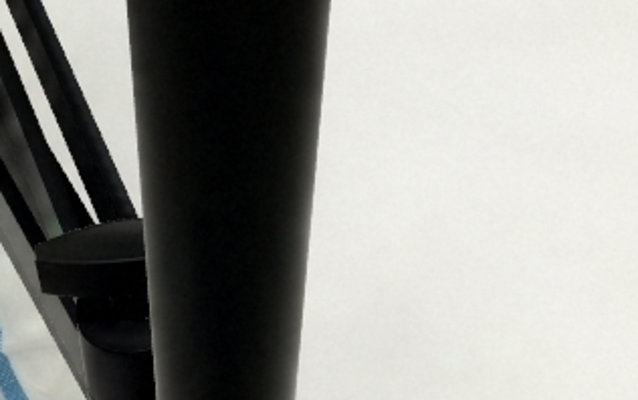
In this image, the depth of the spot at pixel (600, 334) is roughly 566 mm.
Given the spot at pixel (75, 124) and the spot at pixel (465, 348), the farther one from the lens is the spot at pixel (465, 348).
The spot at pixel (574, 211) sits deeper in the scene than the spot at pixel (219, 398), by 408 mm.
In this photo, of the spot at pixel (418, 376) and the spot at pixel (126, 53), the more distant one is the spot at pixel (126, 53).
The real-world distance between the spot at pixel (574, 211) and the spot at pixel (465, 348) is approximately 115 mm.
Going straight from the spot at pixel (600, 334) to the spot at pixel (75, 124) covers 344 mm.
